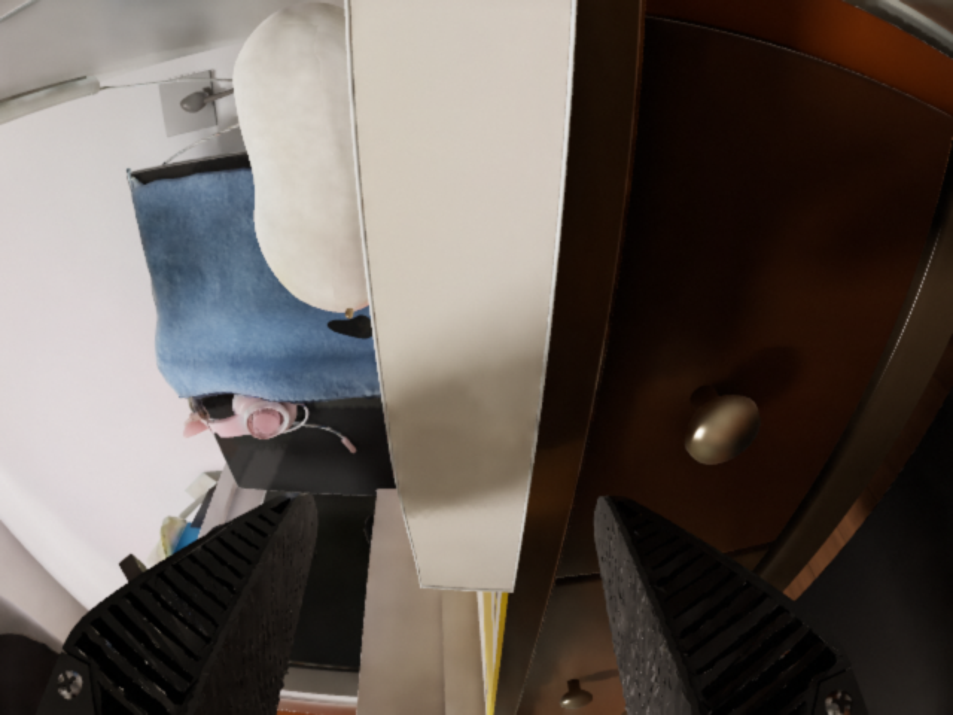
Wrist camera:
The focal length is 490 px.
how much distance between gripper fingers and the white yellow shopping bag @ (498,639)
[a] 43.0 cm
[b] 6.8 cm
[c] 12.6 cm
[d] 23.3 cm
=> c
How far sideways, vertically and forward or back is point (862,227) from the tool tip?
[a] left 13.4 cm, then down 4.7 cm, then forward 6.0 cm
[b] right 13.4 cm, then down 4.7 cm, then forward 6.0 cm
[c] right 13.4 cm, then up 4.7 cm, then forward 6.0 cm
[d] left 13.4 cm, then up 4.7 cm, then forward 6.0 cm
=> c
What is the projected distance from the fingertips to point (311,46) along the approach direction?
[a] 2.2 cm
[b] 3.3 cm
=> a
Give me the fingertip distance to point (702,197).
[a] 9.9 cm
[b] 3.3 cm
[c] 17.3 cm
[d] 5.7 cm
=> a
